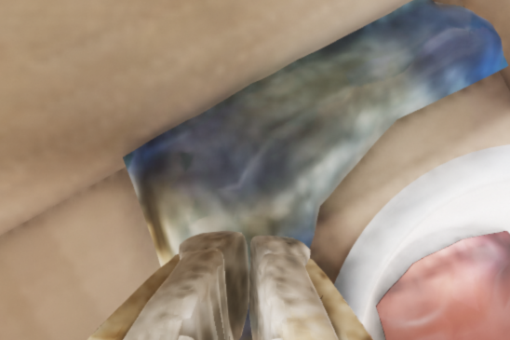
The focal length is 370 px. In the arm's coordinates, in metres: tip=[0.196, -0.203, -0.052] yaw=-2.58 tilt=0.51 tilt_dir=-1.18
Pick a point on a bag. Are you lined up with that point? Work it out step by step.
Bag: at (222, 155)
Where the gripper would land: (248, 244)
Gap right in the picture ≈ -0.009 m
Gap up in the picture ≈ 0.029 m
Picture right, in the arm's axes = (cos(yaw), sin(yaw)) = (cos(-2.58), sin(-2.58)) = (-0.846, -0.533)
Picture up, in the arm's axes = (-sin(yaw), cos(yaw)) = (0.533, -0.846)
Move = gap right × picture right + gap up × picture up = -0.009 × (-0.846, -0.533) + 0.029 × (0.533, -0.846) = (0.023, -0.020) m
Goal = tip + move = (0.196, -0.203) + (0.023, -0.020) = (0.219, -0.223) m
Distance to move = √(0.023² + (-0.020)²) = 0.030 m
Lined up (within 0.02 m)? 0.030 ≥ 0.02, so no
